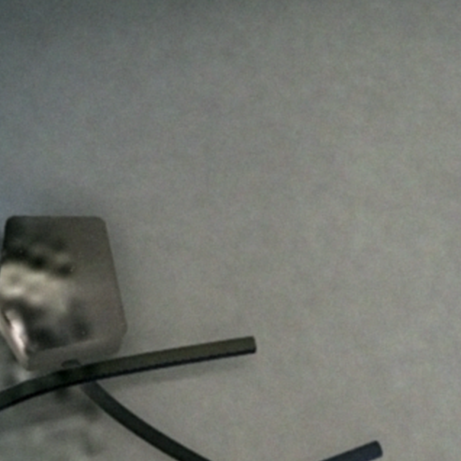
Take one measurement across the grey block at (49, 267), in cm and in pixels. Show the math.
True size ≈ 5.9 cm
Endpoints: (39, 216), (68, 359)
Apparent size = sqrt((68 - 39)^2 + (359 - 216)^2) = 146 px
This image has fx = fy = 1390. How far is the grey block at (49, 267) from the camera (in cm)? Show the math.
Distance from the camera = focal length * true size / apparent size = 1390 * 5.9 / 146 = 56.2 cm
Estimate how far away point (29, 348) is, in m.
0.534
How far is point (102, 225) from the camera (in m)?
0.561
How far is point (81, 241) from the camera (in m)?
0.556
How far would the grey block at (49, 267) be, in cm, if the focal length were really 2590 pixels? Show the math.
Distance from the camera = focal length * true size / apparent size = 2590 * 5.9 / 146 = 104.7 cm
